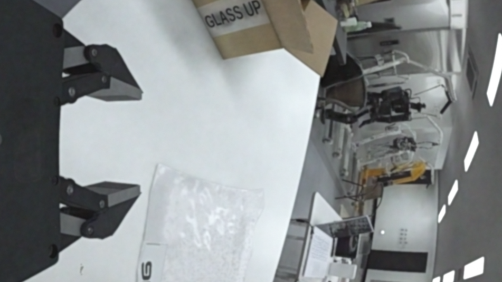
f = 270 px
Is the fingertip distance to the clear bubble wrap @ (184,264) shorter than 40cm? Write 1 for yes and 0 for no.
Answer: 1
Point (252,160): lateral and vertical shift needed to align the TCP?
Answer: Right by 6.1cm / down by 3.0cm
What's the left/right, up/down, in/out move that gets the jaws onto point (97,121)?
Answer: Left by 7.4cm / up by 2.0cm / forward by 7.1cm
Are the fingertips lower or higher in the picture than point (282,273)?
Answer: Higher
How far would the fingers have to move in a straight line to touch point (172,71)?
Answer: ~18.3cm
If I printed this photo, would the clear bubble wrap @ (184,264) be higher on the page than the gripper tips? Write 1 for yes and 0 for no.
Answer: 0
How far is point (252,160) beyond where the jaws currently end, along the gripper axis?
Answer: ~32.7cm
